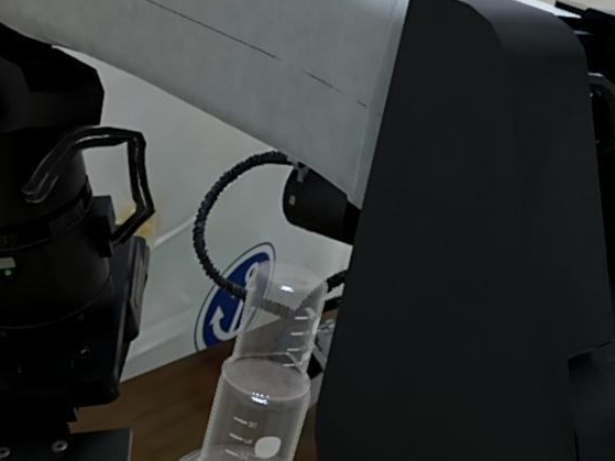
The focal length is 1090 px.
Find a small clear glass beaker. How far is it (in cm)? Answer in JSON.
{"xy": [267, 366], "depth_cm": 58.7}
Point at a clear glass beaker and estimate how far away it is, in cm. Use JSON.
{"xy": [239, 425], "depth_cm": 59.4}
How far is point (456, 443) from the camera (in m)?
0.220
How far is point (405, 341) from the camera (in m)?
0.224
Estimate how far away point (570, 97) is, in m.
0.217
